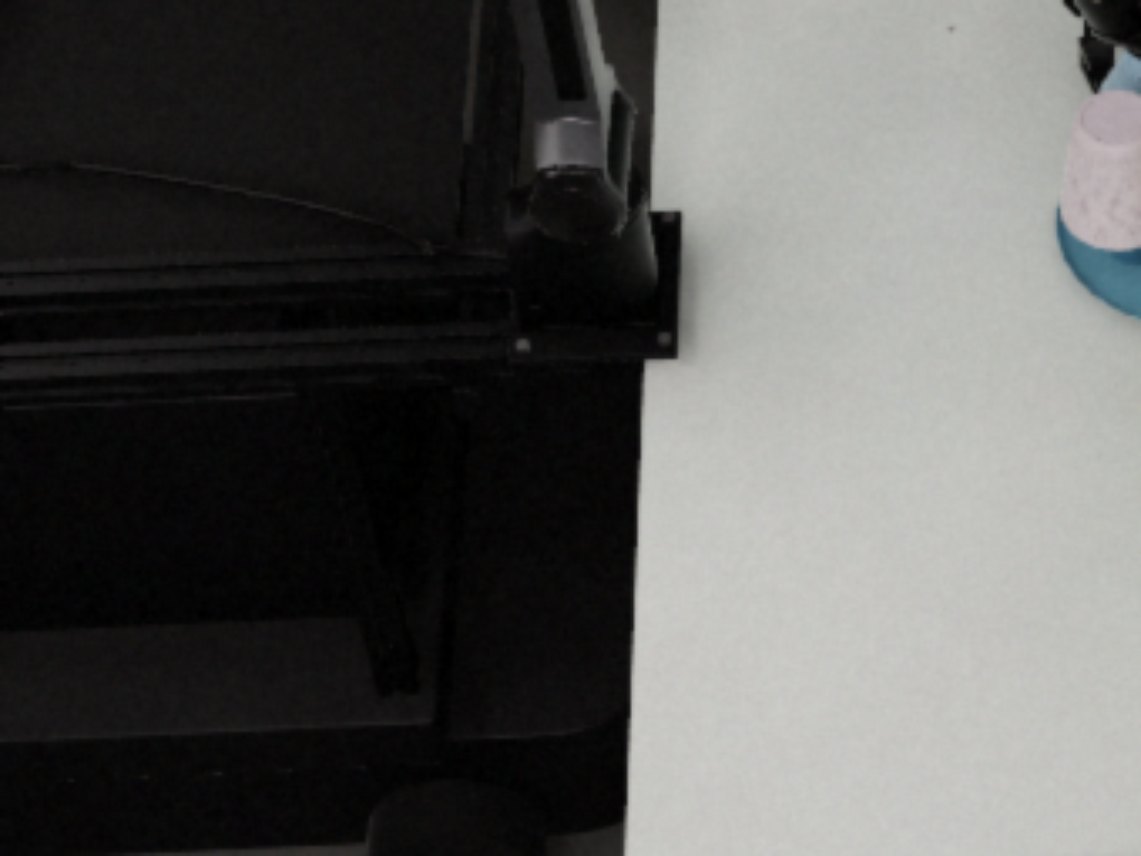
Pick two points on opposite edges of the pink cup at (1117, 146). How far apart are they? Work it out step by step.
Real span ≈ 10.6 cm
Edge pixels: (1117, 90), (1117, 250)
Apparent span = 250 - 90 = 160 px
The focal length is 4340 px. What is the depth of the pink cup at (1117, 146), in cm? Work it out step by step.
Distance = focal length * real span / apparent span = 4340 * 10.6 / 160 = 287.5 cm
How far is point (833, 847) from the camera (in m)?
2.622
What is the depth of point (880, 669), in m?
2.704
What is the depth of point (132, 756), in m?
3.314
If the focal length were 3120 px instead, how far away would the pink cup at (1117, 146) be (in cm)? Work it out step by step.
Distance = focal length * real span / apparent span = 3120 * 10.6 / 160 = 206.7 cm
